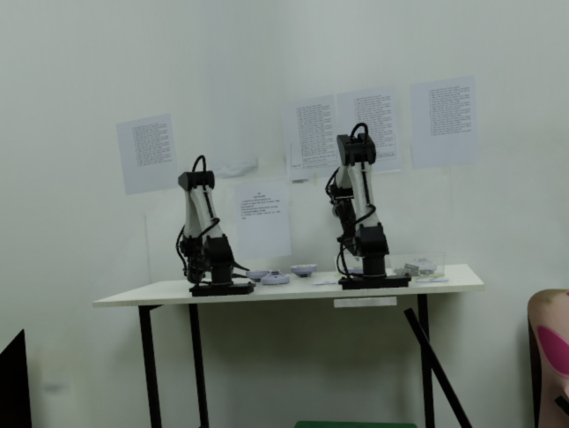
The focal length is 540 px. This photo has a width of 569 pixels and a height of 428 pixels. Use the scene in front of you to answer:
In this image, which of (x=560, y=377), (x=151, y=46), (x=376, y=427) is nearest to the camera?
(x=376, y=427)

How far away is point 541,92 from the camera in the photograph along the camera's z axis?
190.5 centimetres

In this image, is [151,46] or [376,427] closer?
[376,427]

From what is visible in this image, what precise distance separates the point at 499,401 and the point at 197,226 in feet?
4.071

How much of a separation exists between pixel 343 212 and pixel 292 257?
0.348m

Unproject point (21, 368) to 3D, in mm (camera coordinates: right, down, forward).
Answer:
(-1175, 690, 2314)

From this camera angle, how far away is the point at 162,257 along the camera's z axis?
2231mm

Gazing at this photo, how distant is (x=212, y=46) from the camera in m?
2.165

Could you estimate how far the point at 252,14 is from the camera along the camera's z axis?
6.980 ft

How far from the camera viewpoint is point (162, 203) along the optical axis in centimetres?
222.6

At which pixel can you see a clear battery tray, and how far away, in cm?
[434,265], 164.3 cm

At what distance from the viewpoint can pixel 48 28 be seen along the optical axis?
2332 mm

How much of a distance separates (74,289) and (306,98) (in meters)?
1.281

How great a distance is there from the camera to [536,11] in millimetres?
1907

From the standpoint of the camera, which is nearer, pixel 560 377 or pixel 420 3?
pixel 560 377

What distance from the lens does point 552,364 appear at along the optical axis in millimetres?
1694

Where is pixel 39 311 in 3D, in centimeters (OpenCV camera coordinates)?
(-111.3, 44.1, 237.5)

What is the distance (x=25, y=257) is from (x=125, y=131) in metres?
0.746
